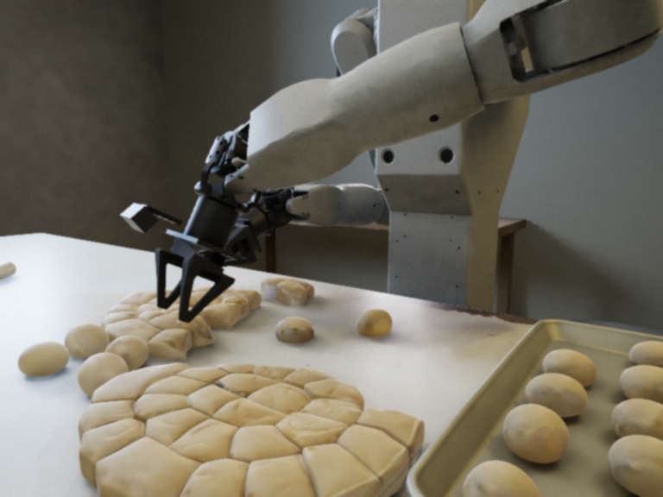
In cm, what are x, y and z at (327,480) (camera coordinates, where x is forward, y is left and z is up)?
(33.0, 0.3, -16.4)

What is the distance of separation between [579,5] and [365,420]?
40.8 centimetres

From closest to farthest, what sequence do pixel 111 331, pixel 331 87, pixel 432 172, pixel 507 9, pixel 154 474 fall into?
pixel 154 474, pixel 507 9, pixel 331 87, pixel 111 331, pixel 432 172

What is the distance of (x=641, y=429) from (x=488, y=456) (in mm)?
134

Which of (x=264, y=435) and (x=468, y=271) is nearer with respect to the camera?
(x=264, y=435)

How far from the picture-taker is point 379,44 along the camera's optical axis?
2.886 feet

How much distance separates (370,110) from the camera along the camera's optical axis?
1.659 ft

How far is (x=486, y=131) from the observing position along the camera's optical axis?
34.70 inches

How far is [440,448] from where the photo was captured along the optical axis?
357mm

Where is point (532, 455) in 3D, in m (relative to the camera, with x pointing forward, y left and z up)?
(0.373, -0.161, -0.166)

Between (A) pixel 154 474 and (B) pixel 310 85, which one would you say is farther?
(B) pixel 310 85

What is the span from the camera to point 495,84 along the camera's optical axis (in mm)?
470

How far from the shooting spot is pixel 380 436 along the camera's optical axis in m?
0.380

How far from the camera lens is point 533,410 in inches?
15.47

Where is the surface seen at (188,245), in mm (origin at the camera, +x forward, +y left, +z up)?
(579, 178, 4)

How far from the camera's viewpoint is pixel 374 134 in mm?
524

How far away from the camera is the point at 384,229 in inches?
98.37

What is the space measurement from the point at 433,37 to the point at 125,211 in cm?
40.3

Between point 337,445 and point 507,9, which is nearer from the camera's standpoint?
point 337,445

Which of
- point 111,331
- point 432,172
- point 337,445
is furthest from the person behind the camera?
point 432,172

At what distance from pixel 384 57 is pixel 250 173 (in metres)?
0.211

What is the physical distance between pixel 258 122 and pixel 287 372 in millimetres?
305

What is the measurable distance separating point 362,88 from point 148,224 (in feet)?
0.957
